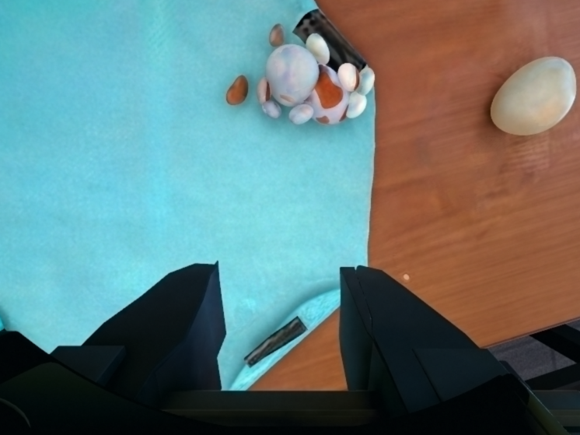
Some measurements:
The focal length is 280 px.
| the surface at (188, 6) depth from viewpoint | 6.9 inches. |
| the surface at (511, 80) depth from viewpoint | 7.2 inches. |
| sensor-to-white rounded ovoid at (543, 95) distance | 6.6 inches. |
